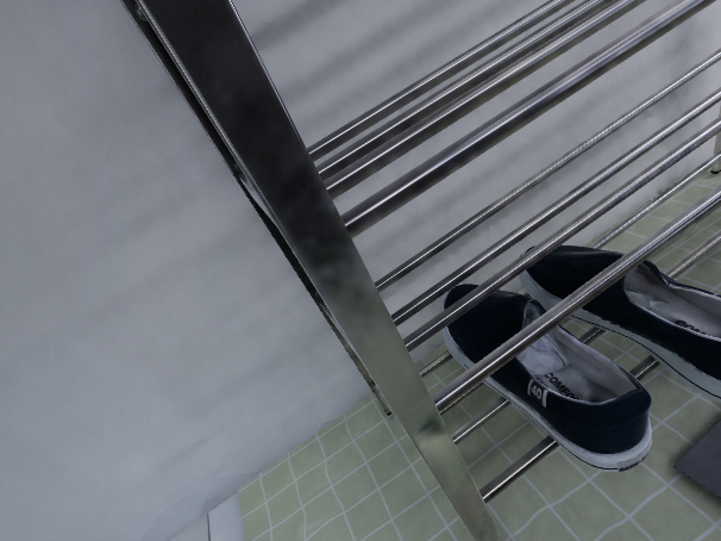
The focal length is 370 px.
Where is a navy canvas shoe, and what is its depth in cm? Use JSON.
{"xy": [553, 377], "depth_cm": 35.6}
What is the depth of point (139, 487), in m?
0.471
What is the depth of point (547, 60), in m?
0.235
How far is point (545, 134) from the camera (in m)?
0.474
